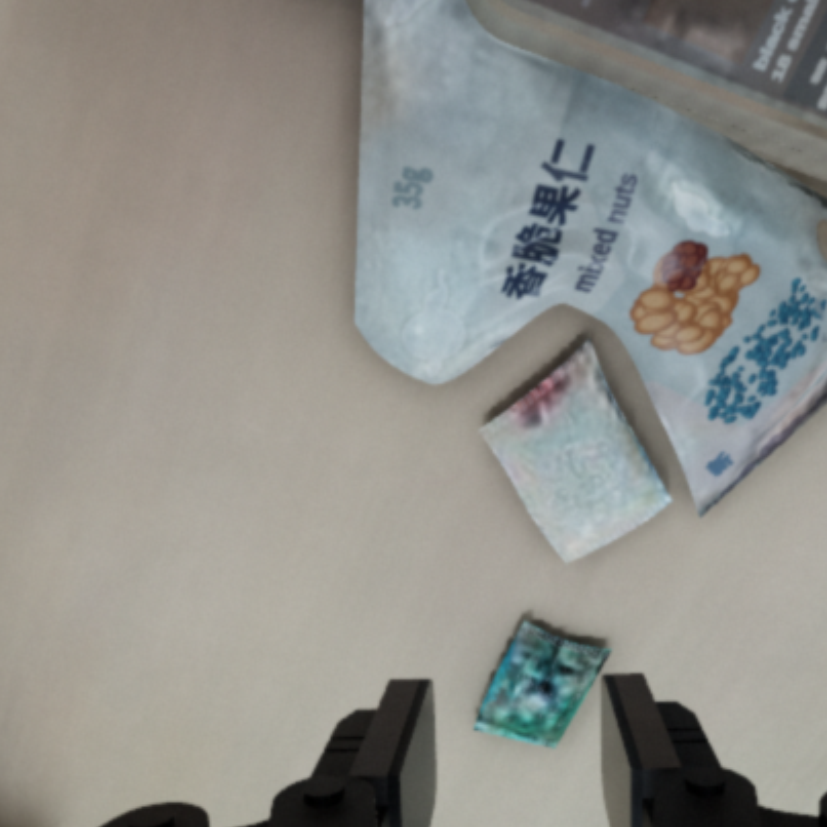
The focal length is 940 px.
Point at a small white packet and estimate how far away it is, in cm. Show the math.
Position in the image: (583, 512)
Edge pixels: (518, 492), (627, 424)
Size in pixels = √((627 − 518)² + (492 − 424)²) = 128 px
Physical size ≈ 4.5 cm
Distance from the camera = focal length × physical size / size in pixels = 940 × 4.5 / 128 = 33.0 cm
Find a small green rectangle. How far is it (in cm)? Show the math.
Position in the image: (538, 686)
Edge pixels: (498, 667), (578, 707)
Size in pixels = √((578 − 498)² + (707 − 667)²) = 89 px
Physical size ≈ 3.6 cm
Distance from the camera = focal length × physical size / size in pixels = 940 × 3.6 / 89 = 38.0 cm
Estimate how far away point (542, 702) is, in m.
0.36
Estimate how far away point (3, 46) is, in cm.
27.8
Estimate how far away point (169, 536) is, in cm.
34.5
